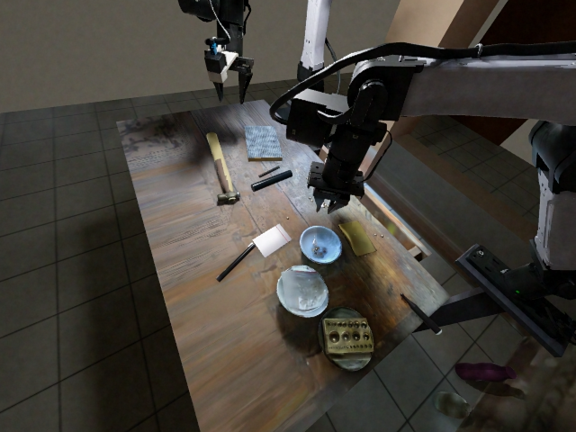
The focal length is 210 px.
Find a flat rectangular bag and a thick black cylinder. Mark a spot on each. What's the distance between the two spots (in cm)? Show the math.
Flat rectangular bag: pixel (268, 247), depth: about 45.8 cm
Thick black cylinder: pixel (265, 182), depth: about 54.6 cm
Gap in the image plane: about 15.6 cm
Depth gap = 54.6 - 45.8 = 8.8 cm
Total distance = sqrt(gap in the image plane^2 + depth gap^2) = sqrt(15.6^2 + 8.8^2) = 17.9 cm
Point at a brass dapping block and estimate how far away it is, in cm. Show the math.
Location: (339, 340)
Edges: (324, 336), (369, 334)
Apparent span = sqrt((369 - 324)^2 + (336 - 334)^2) = 45 px
True span: about 8.1 cm
Distance from the camera = focal length * true span / apparent span = 210 * 8.1 / 45 = 37.8 cm
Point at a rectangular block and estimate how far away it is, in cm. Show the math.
Location: (264, 140)
Edges: (246, 144), (278, 142)
Apparent span = sqrt((278 - 246)^2 + (144 - 142)^2) = 32 px
True span: about 9.9 cm
Distance from the camera = focal length * true span / apparent span = 210 * 9.9 / 32 = 65.0 cm
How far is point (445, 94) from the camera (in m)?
0.228
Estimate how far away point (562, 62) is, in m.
0.194
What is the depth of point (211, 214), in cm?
49.0
